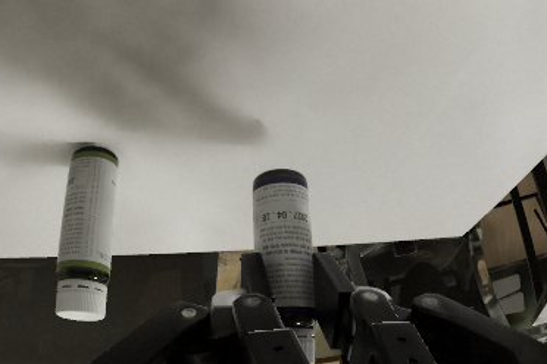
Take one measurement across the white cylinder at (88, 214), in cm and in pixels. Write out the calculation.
Real size ≈ 2.3 cm
Edge pixels: (63, 212), (114, 217)
Apparent size = √((114 - 63)² + (217 - 212)²) = 51 px
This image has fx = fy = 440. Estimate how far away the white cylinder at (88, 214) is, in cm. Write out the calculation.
Distance = focal length × real size / apparent size = 440 × 2.3 / 51 = 19.8 cm
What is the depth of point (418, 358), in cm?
8.8
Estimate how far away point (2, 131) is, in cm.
18.7
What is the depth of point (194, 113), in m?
0.18
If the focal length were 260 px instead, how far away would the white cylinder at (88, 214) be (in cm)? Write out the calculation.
Distance = focal length × real size / apparent size = 260 × 2.3 / 51 = 11.7 cm
